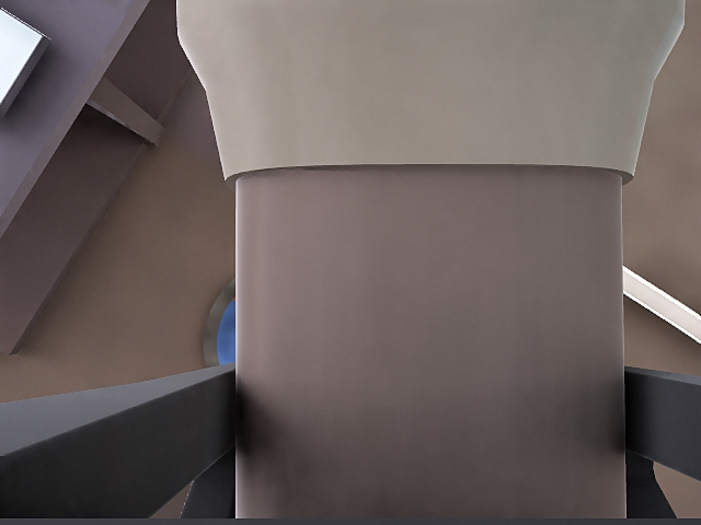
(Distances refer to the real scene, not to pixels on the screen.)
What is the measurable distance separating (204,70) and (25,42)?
5.79 inches

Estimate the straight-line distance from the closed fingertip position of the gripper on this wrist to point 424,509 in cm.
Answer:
3.2

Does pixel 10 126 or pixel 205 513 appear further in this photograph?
pixel 10 126

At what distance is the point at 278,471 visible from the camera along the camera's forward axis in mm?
87

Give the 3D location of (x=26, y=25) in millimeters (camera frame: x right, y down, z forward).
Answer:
(-90, -66, 215)

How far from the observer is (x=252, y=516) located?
0.089 m

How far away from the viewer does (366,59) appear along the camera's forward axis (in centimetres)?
8.4

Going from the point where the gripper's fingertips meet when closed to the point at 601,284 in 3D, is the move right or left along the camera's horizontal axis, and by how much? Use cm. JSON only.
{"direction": "right", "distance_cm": 1.9}

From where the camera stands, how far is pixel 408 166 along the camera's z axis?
0.283 feet

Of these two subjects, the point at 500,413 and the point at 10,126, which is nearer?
the point at 500,413

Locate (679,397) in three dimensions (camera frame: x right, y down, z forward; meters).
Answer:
(0.035, 0.014, 0.082)

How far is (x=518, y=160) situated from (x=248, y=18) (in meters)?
0.034

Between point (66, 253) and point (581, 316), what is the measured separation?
0.895ft

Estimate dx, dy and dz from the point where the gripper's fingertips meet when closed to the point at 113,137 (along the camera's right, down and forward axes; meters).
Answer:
(-0.108, -0.073, 0.202)

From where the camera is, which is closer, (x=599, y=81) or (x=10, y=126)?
(x=599, y=81)

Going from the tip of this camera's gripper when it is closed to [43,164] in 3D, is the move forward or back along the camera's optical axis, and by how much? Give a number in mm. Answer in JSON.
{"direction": "forward", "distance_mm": 116}

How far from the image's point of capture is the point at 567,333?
8.6cm

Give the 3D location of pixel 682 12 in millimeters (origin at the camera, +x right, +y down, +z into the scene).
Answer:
(39, -29, 90)

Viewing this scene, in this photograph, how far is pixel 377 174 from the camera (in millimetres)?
86

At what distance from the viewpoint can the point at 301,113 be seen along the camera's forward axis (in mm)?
86

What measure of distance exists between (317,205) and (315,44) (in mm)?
18

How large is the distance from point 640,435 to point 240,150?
5.8 cm

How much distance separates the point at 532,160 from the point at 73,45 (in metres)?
0.180

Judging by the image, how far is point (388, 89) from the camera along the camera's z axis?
84 millimetres

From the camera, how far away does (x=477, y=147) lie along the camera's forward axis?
85 mm
